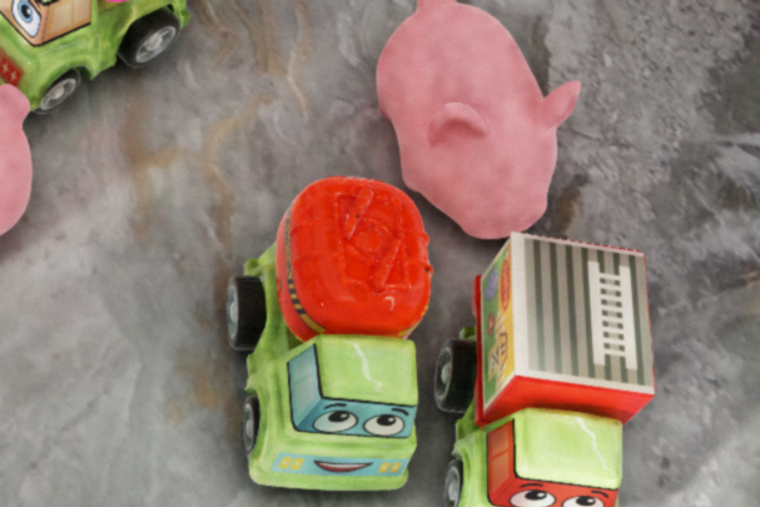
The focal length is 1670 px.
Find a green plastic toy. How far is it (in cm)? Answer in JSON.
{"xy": [374, 262], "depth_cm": 28.5}
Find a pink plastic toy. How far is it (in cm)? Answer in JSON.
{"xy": [448, 115], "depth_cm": 31.2}
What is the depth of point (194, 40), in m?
0.344
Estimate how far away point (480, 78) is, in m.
0.323
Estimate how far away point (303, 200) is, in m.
0.289
